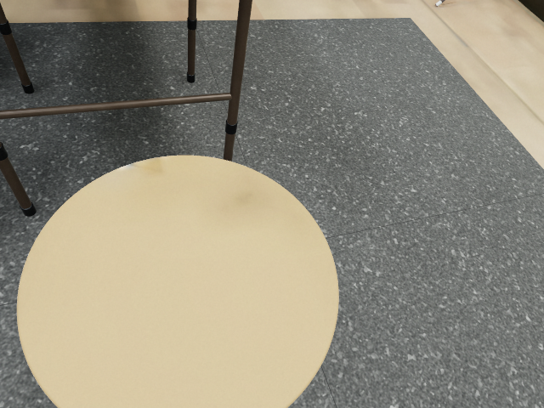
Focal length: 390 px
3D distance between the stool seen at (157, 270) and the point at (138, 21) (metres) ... 1.29
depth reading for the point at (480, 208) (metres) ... 1.17
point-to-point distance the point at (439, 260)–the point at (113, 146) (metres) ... 0.92
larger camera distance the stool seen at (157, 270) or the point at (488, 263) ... point at (488, 263)
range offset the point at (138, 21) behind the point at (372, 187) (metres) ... 0.26
